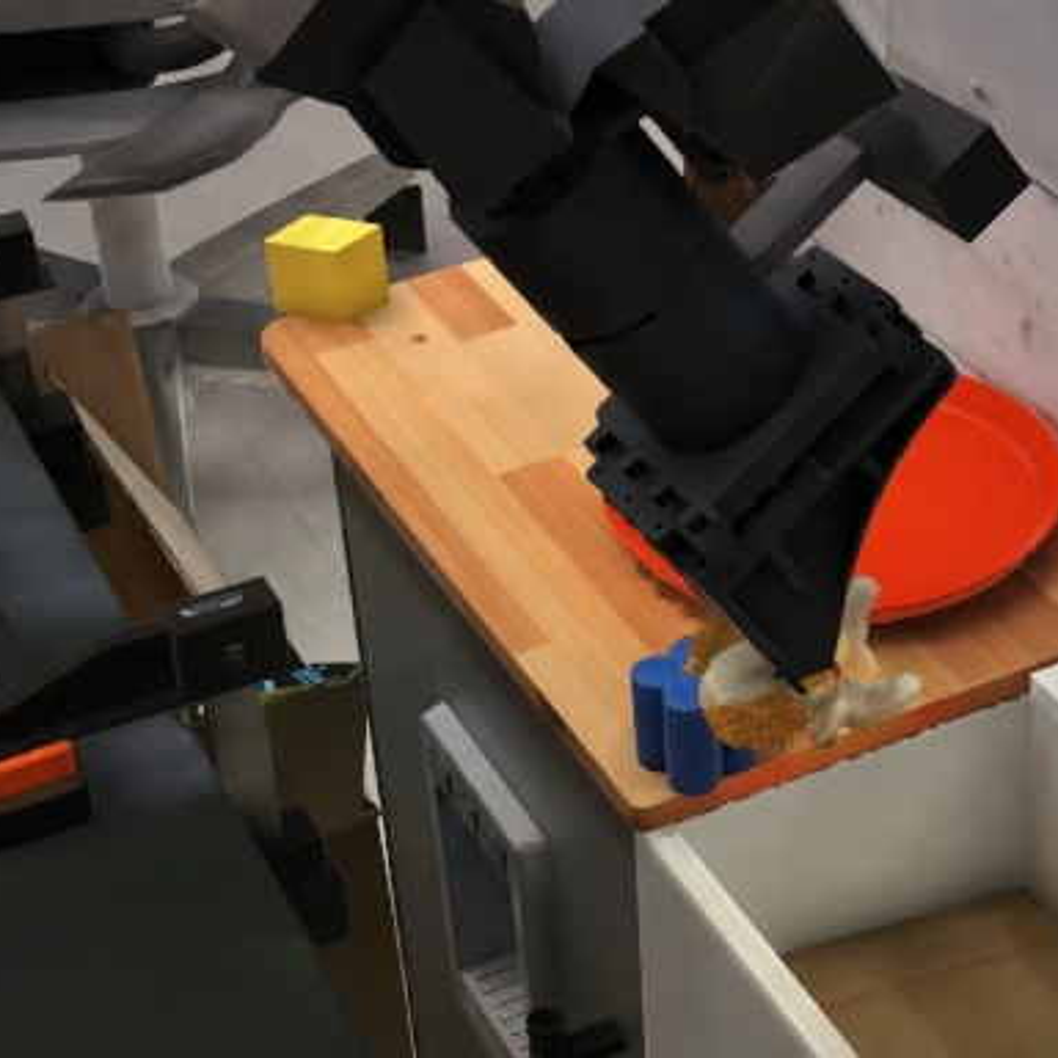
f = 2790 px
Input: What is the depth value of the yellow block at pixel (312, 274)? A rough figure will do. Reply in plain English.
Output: The range from the camera to the yellow block at pixel (312, 274) is 1.3 m.
